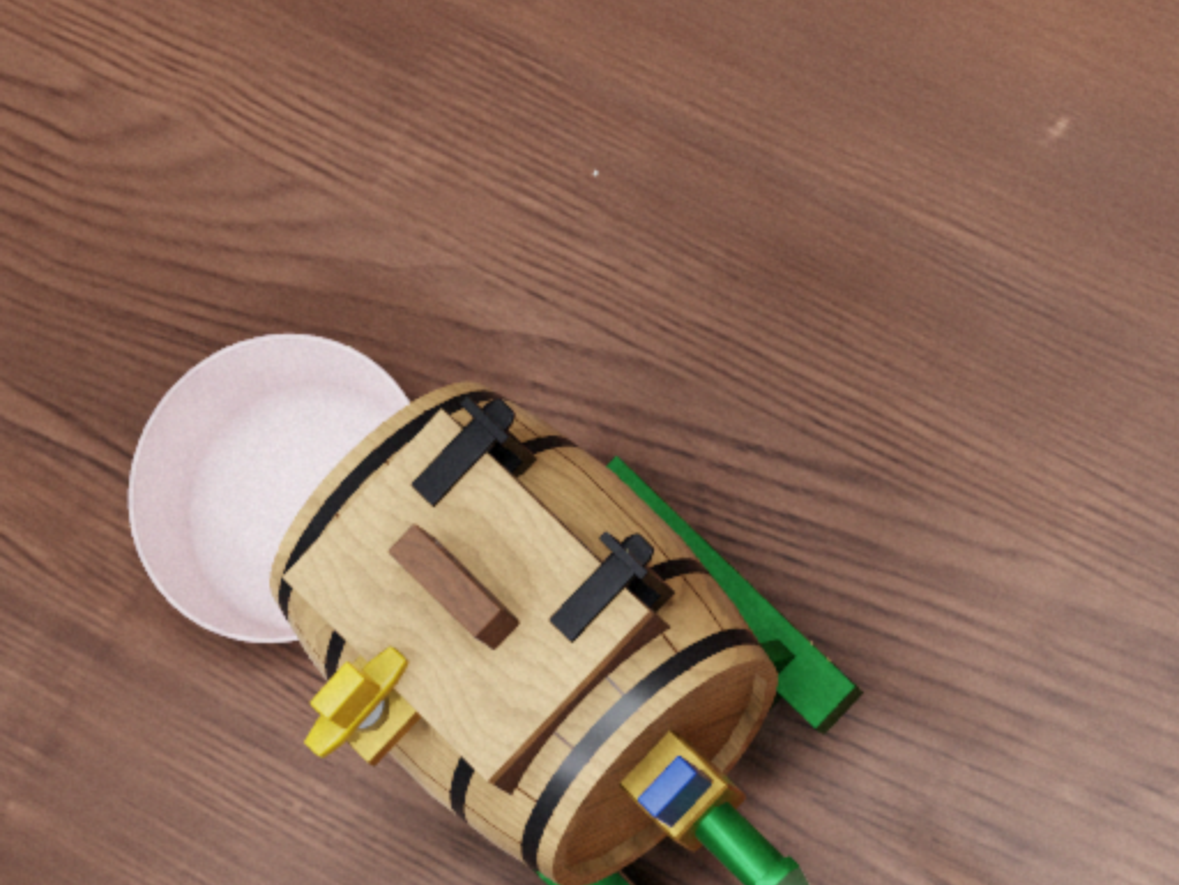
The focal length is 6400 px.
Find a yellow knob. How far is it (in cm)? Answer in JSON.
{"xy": [353, 713], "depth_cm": 223.1}
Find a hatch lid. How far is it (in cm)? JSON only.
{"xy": [482, 545], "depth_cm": 224.6}
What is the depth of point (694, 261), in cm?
245.3
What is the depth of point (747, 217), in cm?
245.1
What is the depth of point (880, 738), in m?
2.399
